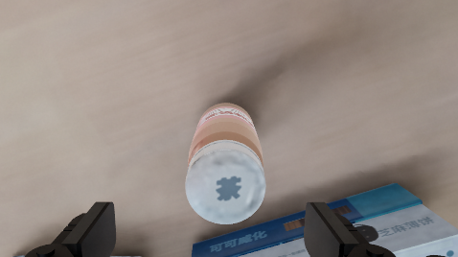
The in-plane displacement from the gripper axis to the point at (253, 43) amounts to 40 mm right and 87 mm up.
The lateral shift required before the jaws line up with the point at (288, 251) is 68 mm right.
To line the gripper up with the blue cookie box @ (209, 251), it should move 0 mm left and 108 mm down.
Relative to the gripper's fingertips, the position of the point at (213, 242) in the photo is lower.
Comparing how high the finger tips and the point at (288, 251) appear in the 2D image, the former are higher.
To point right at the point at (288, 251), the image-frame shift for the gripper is down.
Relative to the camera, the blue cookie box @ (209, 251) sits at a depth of 313 mm.
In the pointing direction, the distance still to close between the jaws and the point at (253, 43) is 163 mm.
